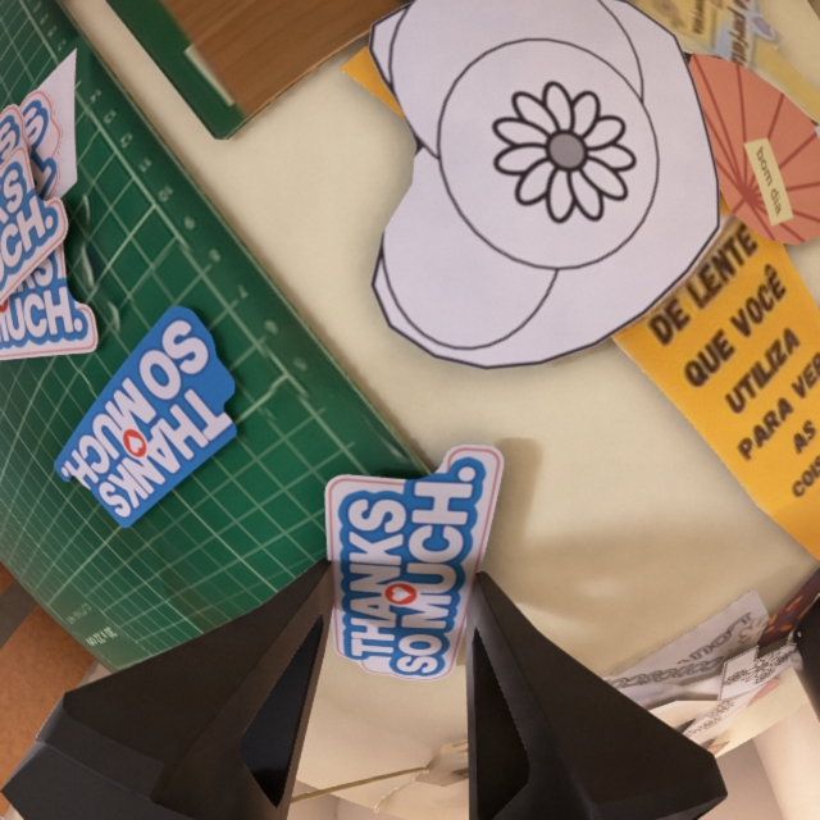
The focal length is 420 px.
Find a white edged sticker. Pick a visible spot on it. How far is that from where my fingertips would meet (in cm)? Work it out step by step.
Where the fingertips would meet: pixel (402, 583), depth: about 10.3 cm
White edged sticker: pixel (402, 542), depth: about 9.4 cm
Forward = object depth - fingertip depth = 9.4 - 10.3 = -0.9 cm
Right of the fingertips: about 0.0 cm
Down from the fingertips: about -1.4 cm
Straight-line distance = sqrt(forward^2 + right^2 + down^2) = sqrt((-0.9)^2 + 0.0^2 + (-1.4)^2) = 1.7 cm
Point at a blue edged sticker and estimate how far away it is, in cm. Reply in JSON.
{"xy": [167, 428], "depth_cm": 9.2}
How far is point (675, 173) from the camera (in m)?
0.063
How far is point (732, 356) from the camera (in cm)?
7.8
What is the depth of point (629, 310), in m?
0.075
